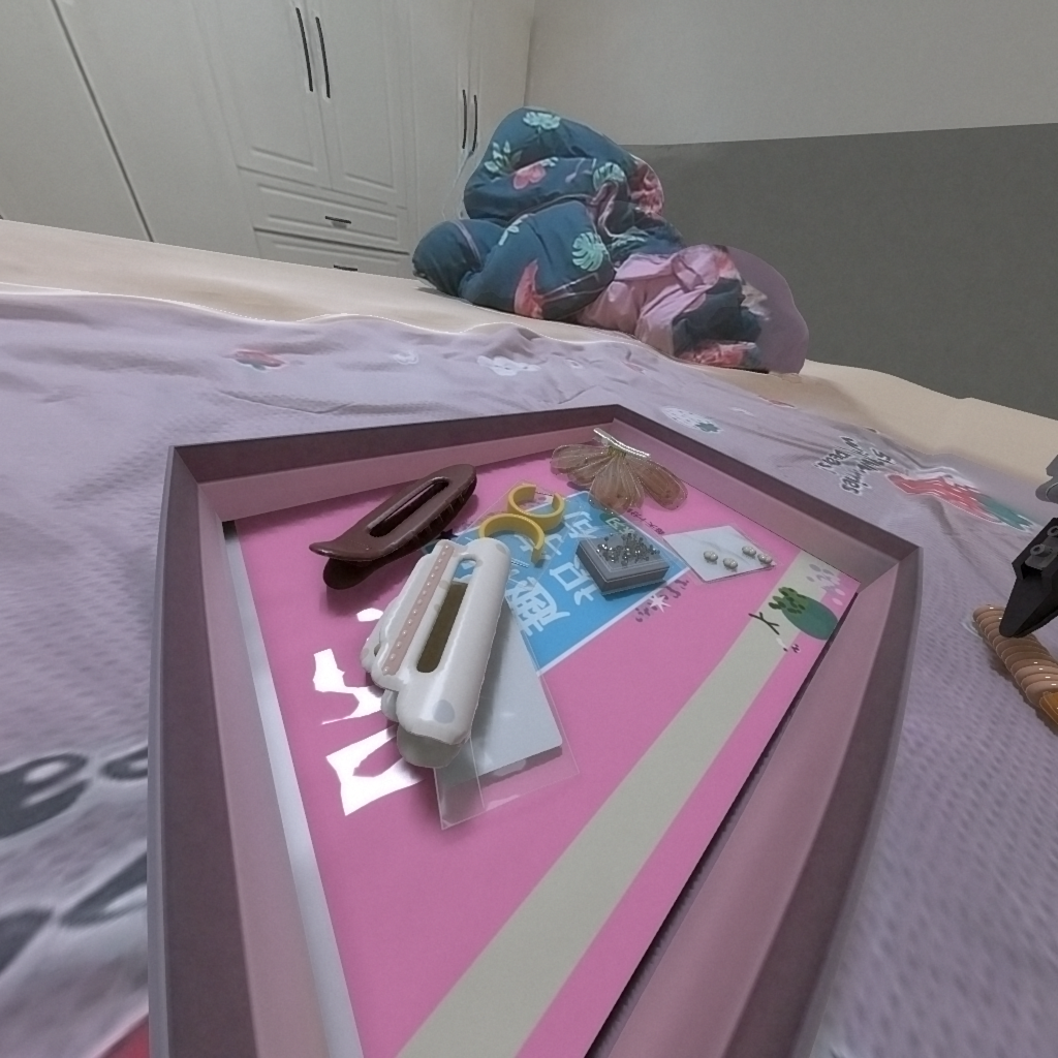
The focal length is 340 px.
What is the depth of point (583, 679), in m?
0.138
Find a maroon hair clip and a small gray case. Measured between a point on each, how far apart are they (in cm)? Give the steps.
Maroon hair clip: pixel (351, 565), depth ≈ 15.1 cm
Small gray case: pixel (635, 561), depth ≈ 17.2 cm
Gap across the image ≈ 13.3 cm
Depth gap = 17.2 − 15.1 = 2.1 cm
Distance = √(gap across the image² + depth gap²) = √(13.3² + 2.1²) = 13.5 cm
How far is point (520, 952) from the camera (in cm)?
8.1
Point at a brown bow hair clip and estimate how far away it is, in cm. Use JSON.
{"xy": [611, 493], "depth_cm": 21.4}
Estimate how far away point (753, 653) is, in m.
0.162
